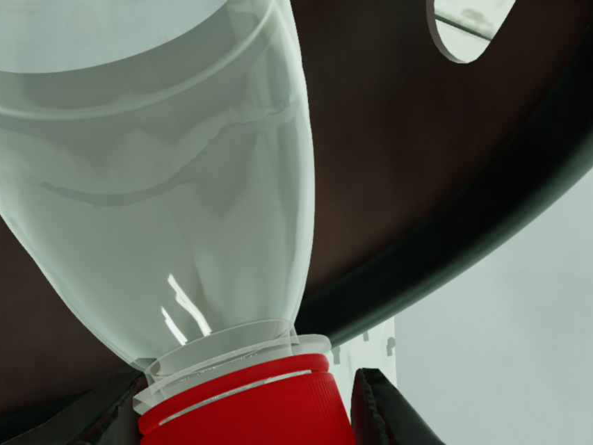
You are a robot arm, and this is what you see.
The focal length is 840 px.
**Depth estimate for pixel (47, 312), please. Roughly is fine.**
20 cm.

**Depth of pixel (580, 384) from the viewer? Roughly is fine.**
62 cm.

**Tell me if pixel (355, 437) is beyond 8 cm from the camera. Return a boolean.**
True

**Quick one: depth of pixel (550, 198)? Roughly is fine.**
14 cm.

